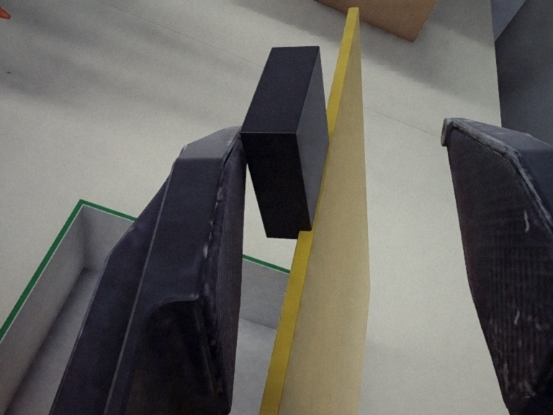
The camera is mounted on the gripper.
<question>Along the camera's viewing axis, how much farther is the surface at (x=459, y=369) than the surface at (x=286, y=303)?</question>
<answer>240 millimetres</answer>
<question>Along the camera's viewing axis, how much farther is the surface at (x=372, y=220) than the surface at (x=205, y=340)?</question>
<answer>325 millimetres</answer>
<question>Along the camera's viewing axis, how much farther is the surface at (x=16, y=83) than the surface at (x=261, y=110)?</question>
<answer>281 millimetres</answer>
